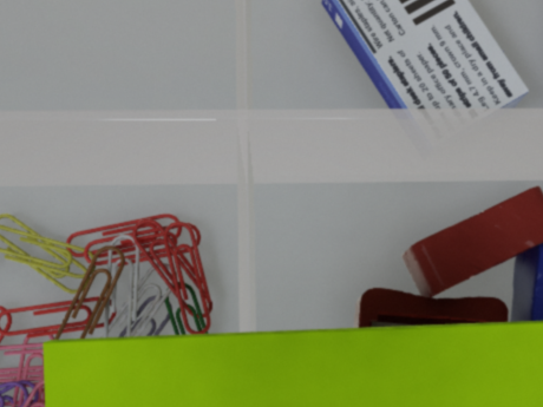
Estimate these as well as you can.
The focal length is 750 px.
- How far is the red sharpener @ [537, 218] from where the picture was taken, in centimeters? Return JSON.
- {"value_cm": 17.0}
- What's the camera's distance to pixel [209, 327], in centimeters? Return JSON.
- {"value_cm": 18.1}
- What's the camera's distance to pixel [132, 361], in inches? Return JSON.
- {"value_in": 4.1}
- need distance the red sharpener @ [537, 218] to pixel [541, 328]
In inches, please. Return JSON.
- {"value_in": 2.8}
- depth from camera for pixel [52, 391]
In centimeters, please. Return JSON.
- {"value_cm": 10.5}
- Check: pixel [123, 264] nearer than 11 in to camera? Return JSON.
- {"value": true}
